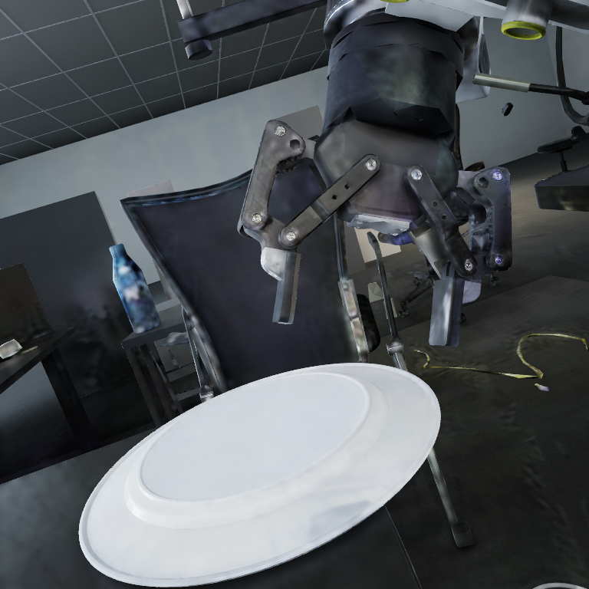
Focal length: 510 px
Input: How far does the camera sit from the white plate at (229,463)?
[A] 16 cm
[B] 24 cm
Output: [B] 24 cm
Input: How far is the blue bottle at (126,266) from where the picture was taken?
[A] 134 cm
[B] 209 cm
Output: [B] 209 cm
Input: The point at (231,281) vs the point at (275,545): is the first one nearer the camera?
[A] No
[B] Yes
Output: [A] No
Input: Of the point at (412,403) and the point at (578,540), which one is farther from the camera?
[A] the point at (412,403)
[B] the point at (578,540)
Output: [B] the point at (578,540)
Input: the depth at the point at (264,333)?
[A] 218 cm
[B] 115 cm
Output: [B] 115 cm
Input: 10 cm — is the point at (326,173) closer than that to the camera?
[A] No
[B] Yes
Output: [A] No
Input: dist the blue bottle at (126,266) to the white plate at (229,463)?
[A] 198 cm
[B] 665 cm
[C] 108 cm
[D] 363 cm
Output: [A] 198 cm
